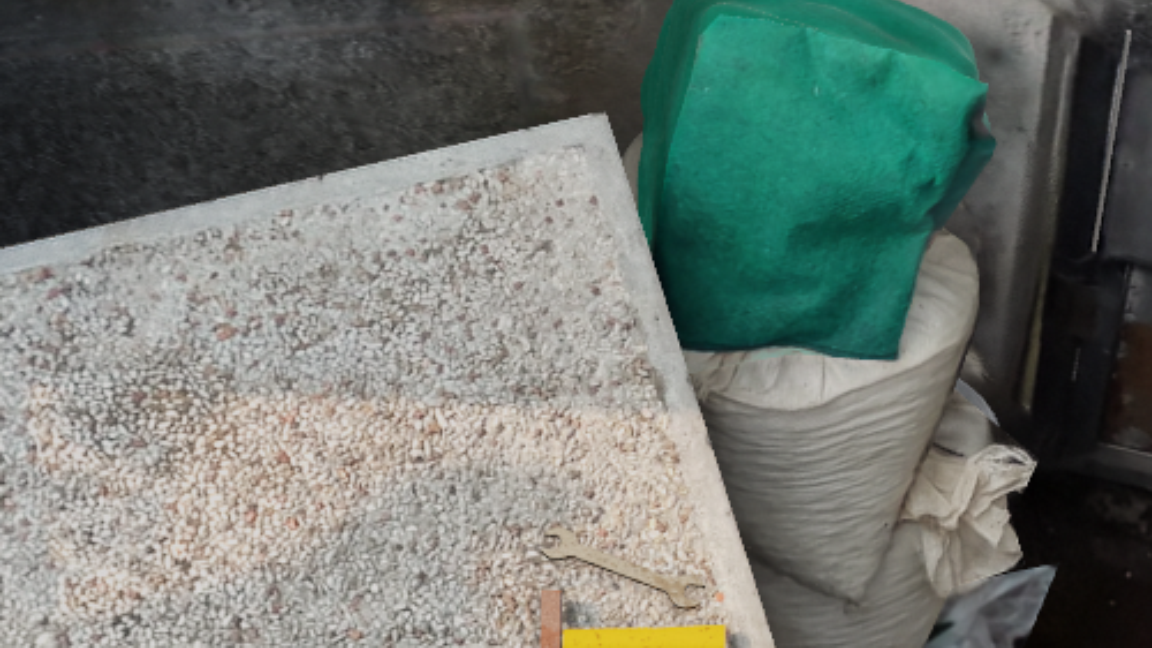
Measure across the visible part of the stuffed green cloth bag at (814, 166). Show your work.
Actual size ≈ 32.1 cm
Edge pixels: (638, 166), (985, 166)
Apparent size = 985 - 638 = 347 px
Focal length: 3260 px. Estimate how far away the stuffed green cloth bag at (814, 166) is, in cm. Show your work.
Distance = focal length * actual size / apparent size = 3260 * 32.1 / 347 = 301.6 cm
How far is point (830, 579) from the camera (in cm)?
303.1
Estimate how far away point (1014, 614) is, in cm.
317.8
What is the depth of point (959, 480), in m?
3.065
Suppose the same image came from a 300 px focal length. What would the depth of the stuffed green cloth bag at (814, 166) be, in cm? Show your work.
Distance = focal length * actual size / apparent size = 300 * 32.1 / 347 = 27.8 cm
